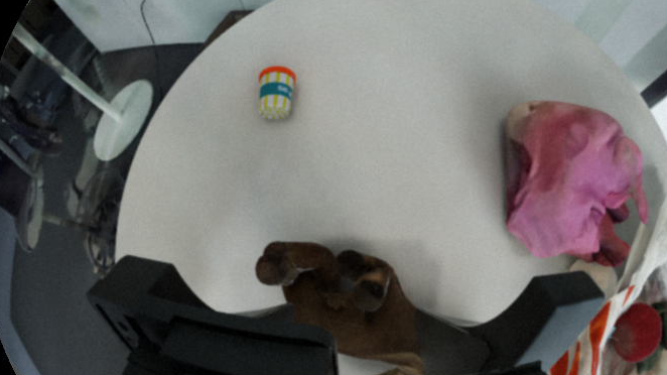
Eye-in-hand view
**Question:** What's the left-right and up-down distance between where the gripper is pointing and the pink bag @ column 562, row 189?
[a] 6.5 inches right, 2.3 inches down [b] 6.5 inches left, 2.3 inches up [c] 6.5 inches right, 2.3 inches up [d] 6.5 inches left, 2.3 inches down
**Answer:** c

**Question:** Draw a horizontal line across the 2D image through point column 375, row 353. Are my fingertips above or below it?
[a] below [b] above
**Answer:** b

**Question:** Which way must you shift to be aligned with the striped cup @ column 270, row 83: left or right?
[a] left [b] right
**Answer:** a

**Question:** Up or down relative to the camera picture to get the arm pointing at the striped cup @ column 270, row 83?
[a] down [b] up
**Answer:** b

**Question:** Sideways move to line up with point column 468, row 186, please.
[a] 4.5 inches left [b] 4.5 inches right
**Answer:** b

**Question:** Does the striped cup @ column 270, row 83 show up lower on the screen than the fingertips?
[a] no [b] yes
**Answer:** a

